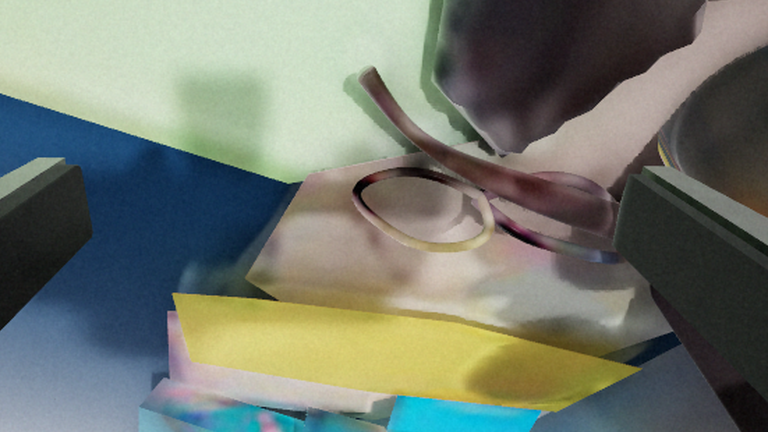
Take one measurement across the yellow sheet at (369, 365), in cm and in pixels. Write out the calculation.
True size ≈ 23.9 cm
Edges: (168, 341), (595, 392)
Size in the image = √((595 − 168)² + (392 − 341)²) = 430 px
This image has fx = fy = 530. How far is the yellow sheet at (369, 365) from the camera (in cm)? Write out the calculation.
Depth = focal length × true size ÷ size in the image = 530 × 23.9 ÷ 430 = 29.5 cm
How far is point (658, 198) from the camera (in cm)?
7.1
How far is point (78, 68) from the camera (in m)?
0.16
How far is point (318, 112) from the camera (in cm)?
17.3
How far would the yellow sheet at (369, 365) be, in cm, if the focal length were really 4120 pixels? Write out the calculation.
Depth = focal length × true size ÷ size in the image = 4120 × 23.9 ÷ 430 = 229.0 cm
